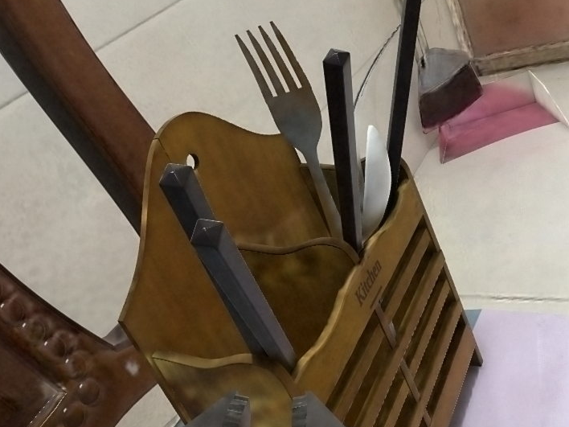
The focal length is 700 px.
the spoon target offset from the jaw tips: right: 4.2 cm, up: 2.0 cm, forward: 17.7 cm
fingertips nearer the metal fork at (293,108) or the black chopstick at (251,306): the black chopstick
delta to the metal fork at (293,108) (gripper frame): right: 0.2 cm, up: 5.6 cm, forward: 22.7 cm
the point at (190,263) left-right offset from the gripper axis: left: 4.1 cm
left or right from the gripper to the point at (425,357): right
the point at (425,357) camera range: 38.9 cm
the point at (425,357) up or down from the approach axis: down
